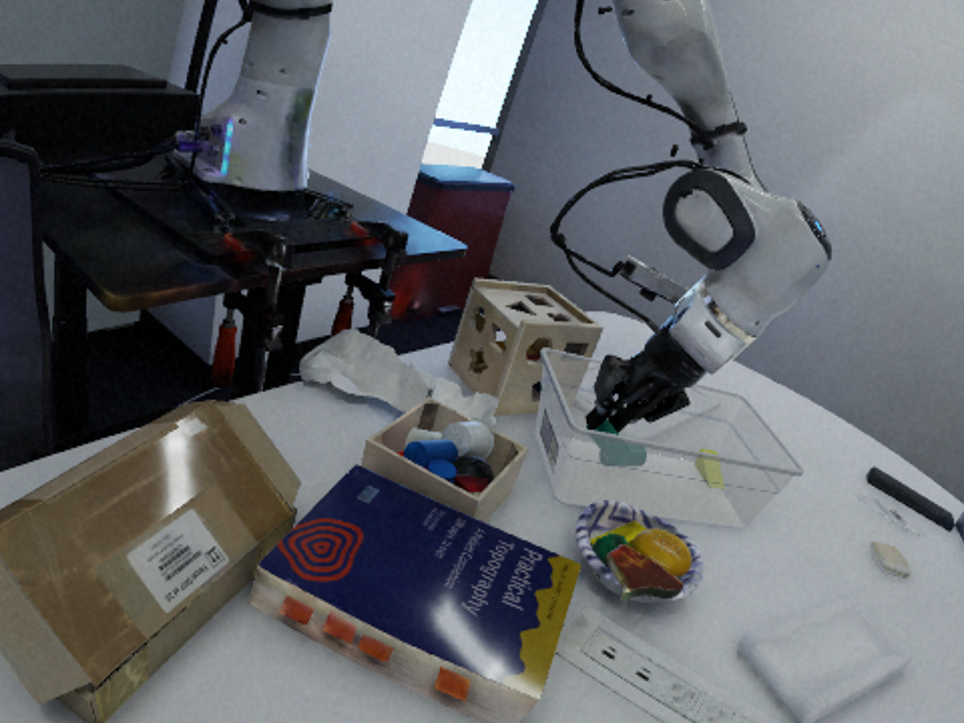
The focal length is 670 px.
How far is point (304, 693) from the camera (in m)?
0.451
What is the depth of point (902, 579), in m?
0.874
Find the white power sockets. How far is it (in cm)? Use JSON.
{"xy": [671, 701], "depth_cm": 55.5}
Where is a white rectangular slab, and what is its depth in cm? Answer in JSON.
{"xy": [816, 653], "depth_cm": 64.4}
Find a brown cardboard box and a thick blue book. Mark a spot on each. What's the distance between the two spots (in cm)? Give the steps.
Brown cardboard box: at (135, 559), depth ≈ 40.5 cm
Thick blue book: at (440, 585), depth ≈ 54.0 cm
Offset across the image ≈ 20.7 cm
Depth offset = 54.0 − 40.5 = 13.5 cm
Distance = √(offset across the image² + depth offset²) = √(20.7² + 13.5²) = 24.7 cm
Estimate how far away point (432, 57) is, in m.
2.051
